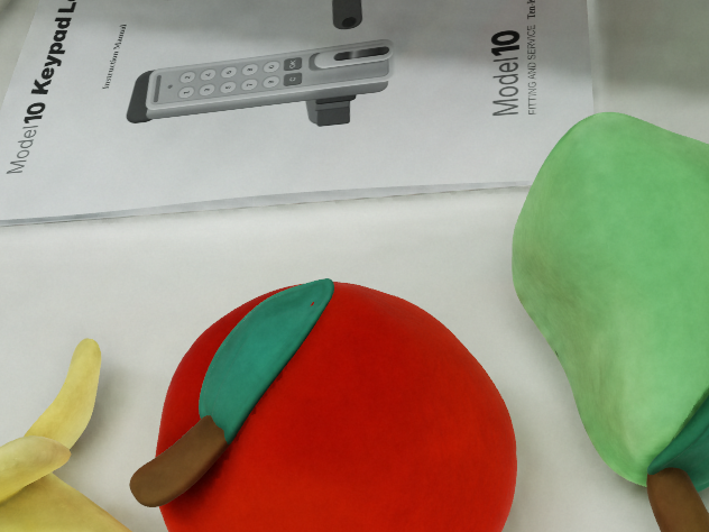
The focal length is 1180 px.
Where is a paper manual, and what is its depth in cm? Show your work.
Position in the image: (162, 55)
Edges: (15, 66), (587, 21)
Apparent span = sqrt((587 - 15)^2 + (66 - 21)^2) = 574 px
Physical span ≈ 21.1 cm
Distance = focal length * physical span / apparent span = 1180 * 21.1 / 574 = 43.4 cm
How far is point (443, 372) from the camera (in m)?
0.25
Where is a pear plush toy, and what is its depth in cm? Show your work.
Position in the image: (669, 411)
Edges: (641, 119), (641, 484)
Apparent span = 484 - 119 = 365 px
Physical span ≈ 8.0 cm
Distance = focal length * physical span / apparent span = 1180 * 8.0 / 365 = 25.9 cm
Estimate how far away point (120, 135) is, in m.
0.41
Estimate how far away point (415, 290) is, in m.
0.34
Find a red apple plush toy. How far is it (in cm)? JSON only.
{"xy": [397, 449], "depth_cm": 23.0}
